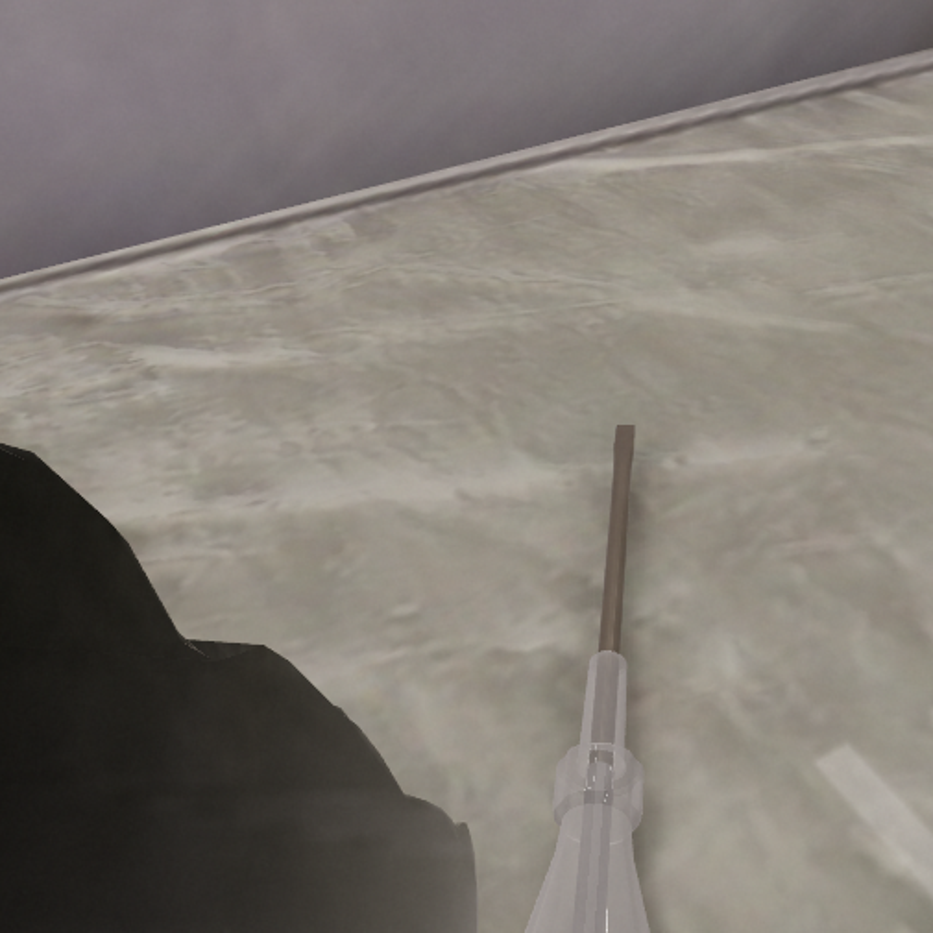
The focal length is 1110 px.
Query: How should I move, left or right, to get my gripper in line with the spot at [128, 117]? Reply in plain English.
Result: Relative to the gripper, the spot at [128, 117] is on the left.
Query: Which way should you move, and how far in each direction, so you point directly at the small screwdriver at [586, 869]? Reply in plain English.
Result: The gripper is lined up with the small screwdriver at [586, 869] once it moves 0.9 cm left and 2.1 cm down.
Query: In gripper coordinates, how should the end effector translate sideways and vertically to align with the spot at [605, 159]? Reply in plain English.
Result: To line the gripper up with the spot at [605, 159] in its own frame, it should move 0.9 cm left and 4.7 cm up.
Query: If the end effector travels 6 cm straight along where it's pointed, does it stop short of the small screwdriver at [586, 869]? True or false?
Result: False
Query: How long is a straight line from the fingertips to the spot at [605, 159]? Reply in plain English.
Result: The spot at [605, 159] sits 22.4 cm from the gripper's fingertips.
